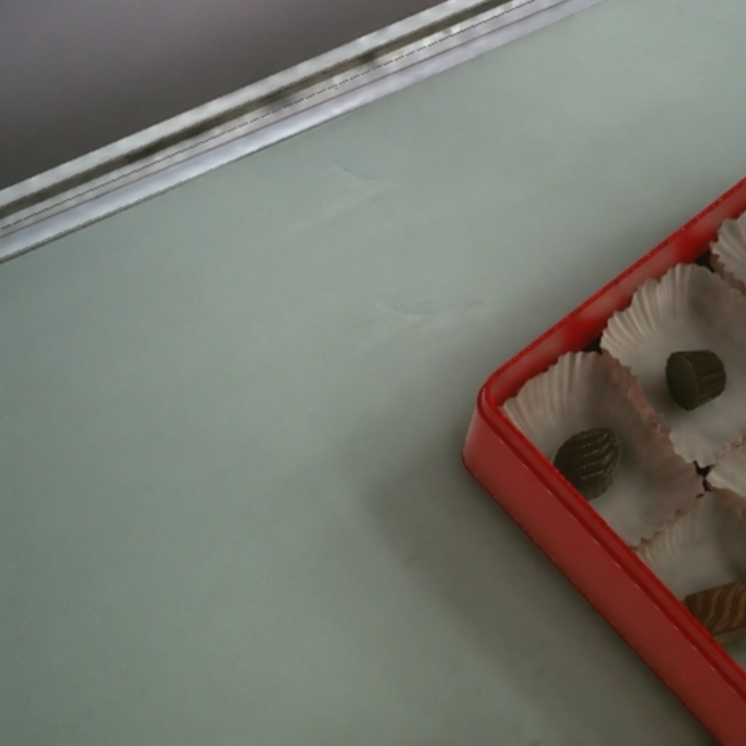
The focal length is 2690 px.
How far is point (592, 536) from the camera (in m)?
1.035
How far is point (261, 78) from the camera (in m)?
1.214
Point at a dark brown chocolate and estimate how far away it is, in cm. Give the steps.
Pixel: (700, 379)
Endpoints: (690, 351), (703, 403)
Apparent size = √((703 − 690)² + (403 − 351)²) = 54 px
Physical size ≈ 2.2 cm
Depth = focal length × physical size / apparent size = 2690 × 2.2 / 54 = 109.6 cm
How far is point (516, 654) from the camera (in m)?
1.068
